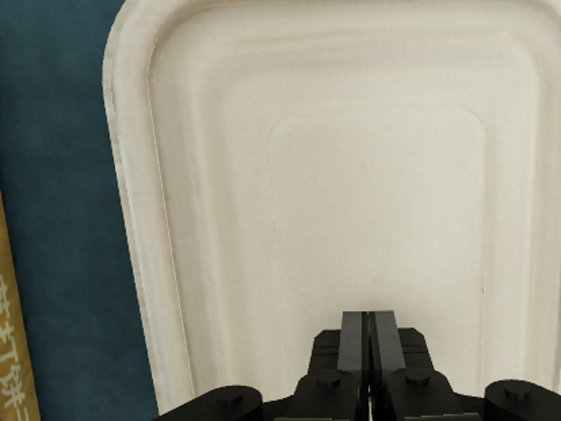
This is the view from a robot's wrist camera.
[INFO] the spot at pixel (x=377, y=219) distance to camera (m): 0.150
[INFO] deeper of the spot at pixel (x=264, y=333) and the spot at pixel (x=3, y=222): spot at pixel (x=3, y=222)
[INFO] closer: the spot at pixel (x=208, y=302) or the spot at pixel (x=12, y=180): spot at pixel (x=208, y=302)
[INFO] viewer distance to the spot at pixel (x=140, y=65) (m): 0.143
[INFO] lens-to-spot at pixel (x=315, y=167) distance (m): 0.147
